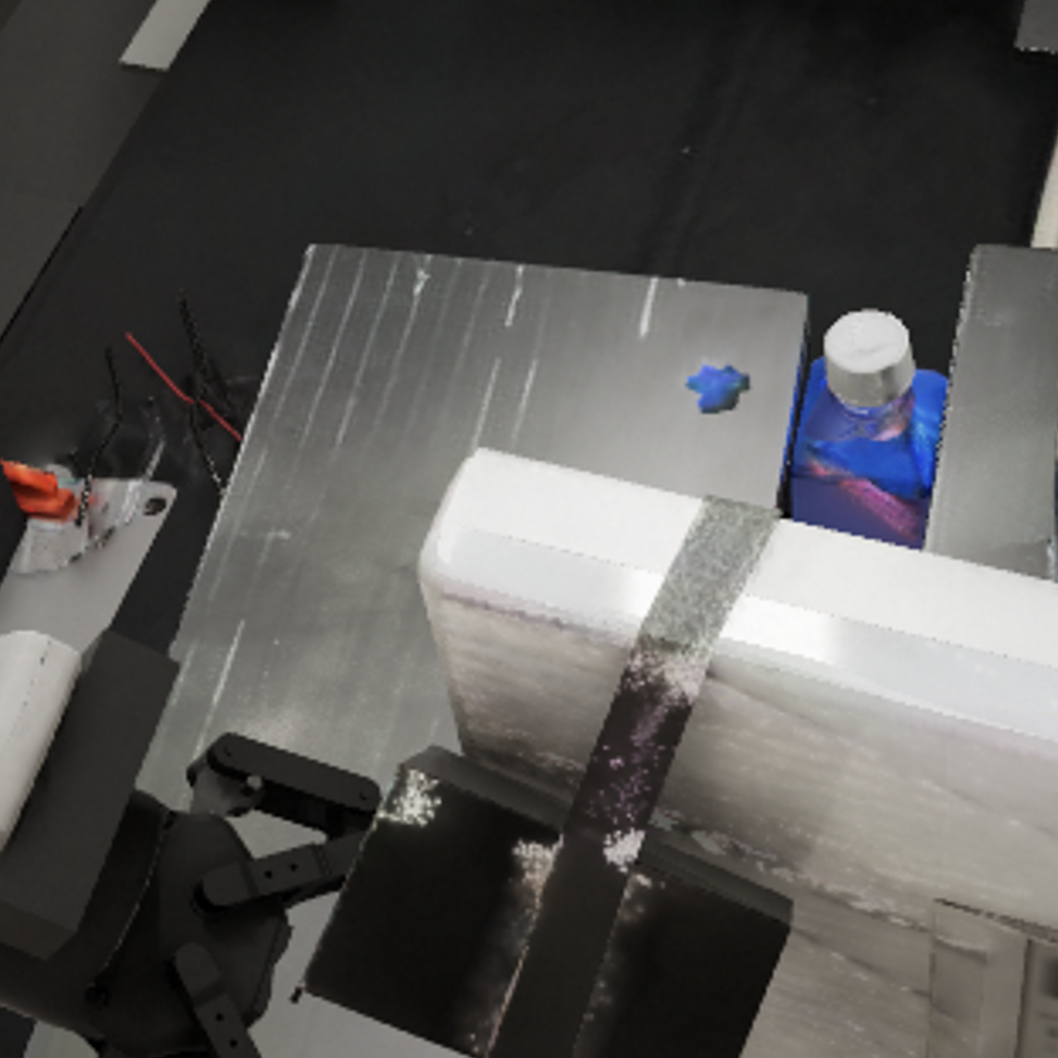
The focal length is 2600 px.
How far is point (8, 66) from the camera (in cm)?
163.8
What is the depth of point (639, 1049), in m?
0.583
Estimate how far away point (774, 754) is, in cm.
58.7
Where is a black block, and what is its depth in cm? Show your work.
Pixel: (462, 818)
Edges: (388, 1023), (484, 766)
Apparent size = sqrt((484 - 388)^2 + (1023 - 766)^2) = 274 px
Real size ≈ 6.5 cm
Distance = focal length * real size / apparent size = 2600 * 6.5 / 274 = 61.7 cm
